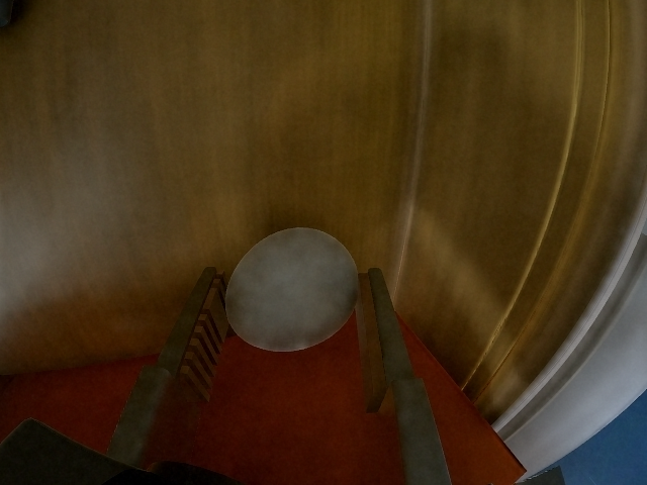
The real-world distance between the white egg at column 296, row 302 and the point at column 149, row 353 is approximately 9.9 cm.
Relative to the camera, the point at column 172, row 195 sits at a depth of 8.8 cm.
The distance between the camera and the white egg at column 296, row 302 comes out to 7.1 cm.
Looking through the camera, the point at column 474, row 208 is about 9.4 cm away.
The range from the camera to the point at column 223, row 150 is 8.8 cm.
